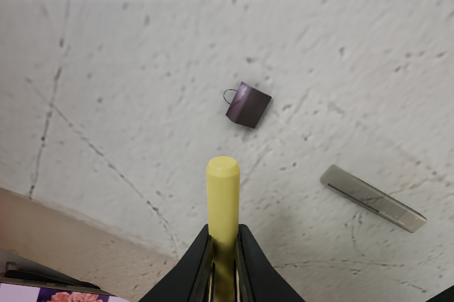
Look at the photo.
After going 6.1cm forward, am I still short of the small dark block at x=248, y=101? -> No
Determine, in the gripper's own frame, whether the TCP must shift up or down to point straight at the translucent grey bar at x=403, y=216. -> Down
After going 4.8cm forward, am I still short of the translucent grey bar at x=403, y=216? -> No
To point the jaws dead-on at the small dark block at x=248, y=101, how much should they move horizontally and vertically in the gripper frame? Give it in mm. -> 12mm to the right, 59mm up
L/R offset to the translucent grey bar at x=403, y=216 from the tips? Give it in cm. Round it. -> 11cm to the right
